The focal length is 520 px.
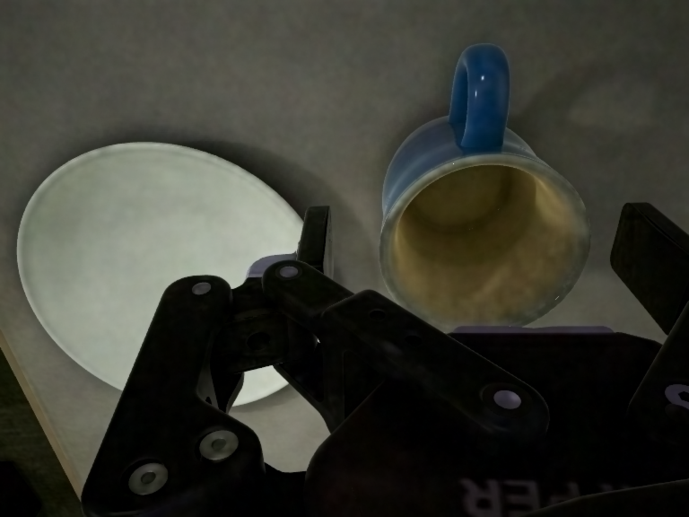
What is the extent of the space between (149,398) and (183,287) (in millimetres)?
33

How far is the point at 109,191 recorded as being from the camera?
0.216m

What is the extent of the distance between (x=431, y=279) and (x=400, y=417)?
10.9 cm

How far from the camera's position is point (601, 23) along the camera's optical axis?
185 mm

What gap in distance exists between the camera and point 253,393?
0.856 feet

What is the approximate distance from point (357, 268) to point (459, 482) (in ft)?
0.565

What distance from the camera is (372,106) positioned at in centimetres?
20.3

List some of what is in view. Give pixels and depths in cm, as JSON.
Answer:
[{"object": "blue cup", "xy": [492, 265], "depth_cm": 19.4}]

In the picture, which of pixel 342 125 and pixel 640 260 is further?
pixel 342 125

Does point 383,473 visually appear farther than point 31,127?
No

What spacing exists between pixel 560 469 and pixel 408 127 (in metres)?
0.158

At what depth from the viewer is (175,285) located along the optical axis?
0.111 m

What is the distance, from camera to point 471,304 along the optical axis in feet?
0.584

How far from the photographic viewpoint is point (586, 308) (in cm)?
24.4

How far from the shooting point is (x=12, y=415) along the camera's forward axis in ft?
3.088

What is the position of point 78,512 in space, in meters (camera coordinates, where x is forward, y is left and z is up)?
(1.076, 0.553, -0.529)

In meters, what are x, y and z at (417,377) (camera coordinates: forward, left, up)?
(0.080, -0.011, -0.018)
